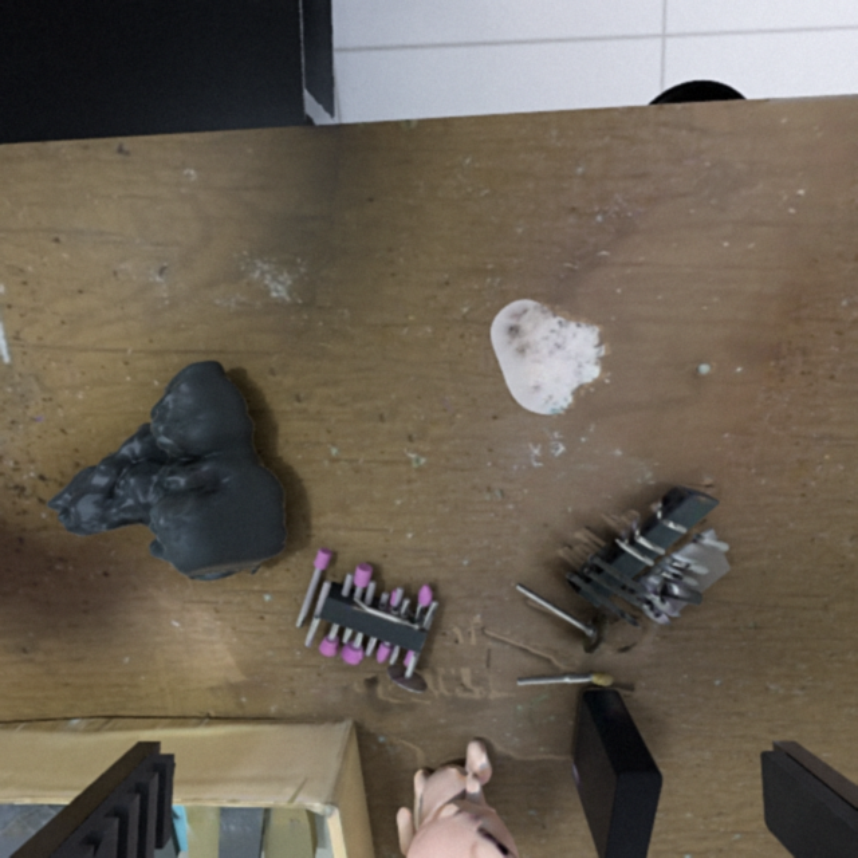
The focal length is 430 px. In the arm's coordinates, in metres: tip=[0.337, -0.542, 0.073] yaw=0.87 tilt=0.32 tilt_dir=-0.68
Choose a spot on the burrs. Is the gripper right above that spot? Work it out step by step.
Burrs: pixel (672, 587)
Going straight down, the gripper lands at: (441, 492)
Error right in the image ≈ 0.098 m
Error up in the image ≈ -0.039 m
Image right, in the arm's axes = (cos(yaw), sin(yaw)) = (cos(0.87), sin(0.87)) = (0.645, 0.764)
Image up, in the arm's axes = (-sin(yaw), cos(yaw)) = (-0.764, 0.645)
Move = error right · image right + error up · image up = 0.098 · (0.645, 0.764) + (-0.039) · (-0.764, 0.645) = (0.093, 0.050) m
Target = tip + move = (0.337, -0.542) + (0.093, 0.050) = (0.430, -0.492) m
Distance to move = √(0.093² + 0.050²) = 0.106 m
Lined up (within 0.02 m)? 0.106 ≥ 0.02, so no
